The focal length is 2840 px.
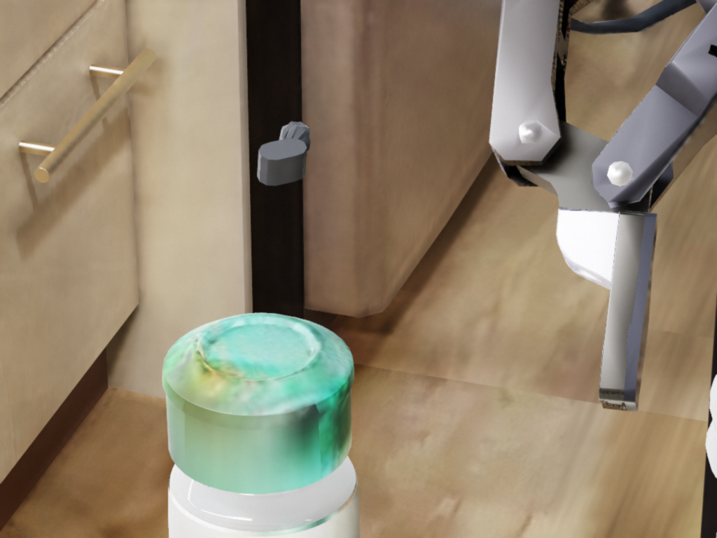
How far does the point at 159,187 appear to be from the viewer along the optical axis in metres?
2.274

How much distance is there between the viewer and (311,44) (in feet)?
7.305

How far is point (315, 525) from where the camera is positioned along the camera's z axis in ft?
1.953

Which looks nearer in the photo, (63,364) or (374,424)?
(63,364)

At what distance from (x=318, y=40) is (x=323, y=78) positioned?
33 millimetres

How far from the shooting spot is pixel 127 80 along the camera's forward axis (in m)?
2.126

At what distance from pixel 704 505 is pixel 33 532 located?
0.903 metres

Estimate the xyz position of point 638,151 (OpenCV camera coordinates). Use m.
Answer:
(0.055, -0.023, 0.558)

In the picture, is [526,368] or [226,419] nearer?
[226,419]

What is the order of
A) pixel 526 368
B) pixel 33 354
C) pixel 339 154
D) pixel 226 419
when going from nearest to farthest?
pixel 226 419, pixel 33 354, pixel 339 154, pixel 526 368

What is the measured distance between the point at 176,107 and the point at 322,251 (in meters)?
0.181

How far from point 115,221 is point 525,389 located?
0.386m

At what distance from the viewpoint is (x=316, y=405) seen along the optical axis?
58.1 cm

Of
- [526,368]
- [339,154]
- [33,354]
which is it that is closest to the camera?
[33,354]

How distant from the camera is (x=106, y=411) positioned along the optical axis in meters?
2.358

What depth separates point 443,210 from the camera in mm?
2460

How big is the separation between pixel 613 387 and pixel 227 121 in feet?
5.504

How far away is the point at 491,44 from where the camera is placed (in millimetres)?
2528

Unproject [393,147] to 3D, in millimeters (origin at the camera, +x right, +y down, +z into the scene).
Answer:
(29, -98, 2293)

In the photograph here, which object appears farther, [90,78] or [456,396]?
[456,396]

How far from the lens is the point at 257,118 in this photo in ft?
7.478

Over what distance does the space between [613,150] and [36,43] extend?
1.522 metres

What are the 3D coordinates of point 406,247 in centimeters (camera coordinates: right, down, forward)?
(4.0, -1.8, 237.4)
